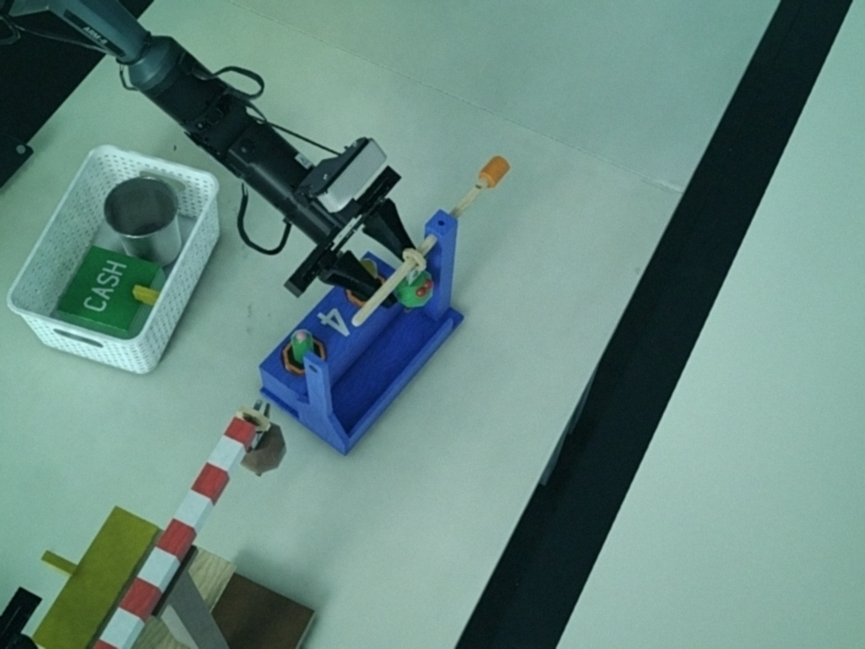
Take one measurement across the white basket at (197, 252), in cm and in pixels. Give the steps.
Real size ~ 22.6 cm
Edges: (70, 352), (164, 159)
Apparent size = sqrt((164 - 70)**2 + (352 - 159)**2) = 215 px
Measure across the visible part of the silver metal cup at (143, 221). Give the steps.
Real size ~ 7.1 cm
Edges: (107, 224), (177, 219)
Apparent size = sqrt((177 - 107)**2 + (224 - 219)**2) = 70 px
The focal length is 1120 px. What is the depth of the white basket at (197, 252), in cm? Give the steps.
Distance = focal length * real size / apparent size = 1120 * 22.6 / 215 = 117.7 cm
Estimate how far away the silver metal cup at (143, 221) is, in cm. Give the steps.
Distance = focal length * real size / apparent size = 1120 * 7.1 / 70 = 113.6 cm
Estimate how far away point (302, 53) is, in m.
1.39
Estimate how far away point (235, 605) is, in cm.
103.8
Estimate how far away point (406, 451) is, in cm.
113.8
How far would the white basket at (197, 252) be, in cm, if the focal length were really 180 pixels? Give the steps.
Distance = focal length * real size / apparent size = 180 * 22.6 / 215 = 18.9 cm
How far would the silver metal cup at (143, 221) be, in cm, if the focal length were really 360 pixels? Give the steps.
Distance = focal length * real size / apparent size = 360 * 7.1 / 70 = 36.5 cm
